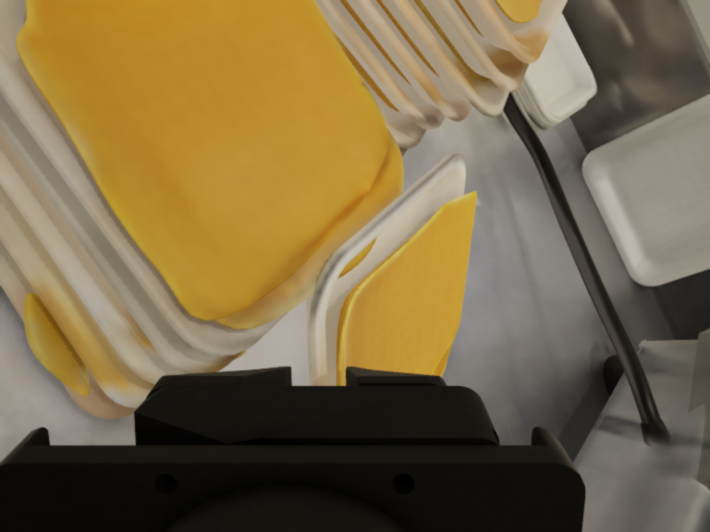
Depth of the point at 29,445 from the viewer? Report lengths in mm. 113 mm
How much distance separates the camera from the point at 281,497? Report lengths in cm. 10.5 cm
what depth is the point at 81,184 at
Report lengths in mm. 165 mm
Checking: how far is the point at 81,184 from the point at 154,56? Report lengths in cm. 5.8 cm
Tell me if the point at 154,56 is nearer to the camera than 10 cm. no
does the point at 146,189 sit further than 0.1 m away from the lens yes
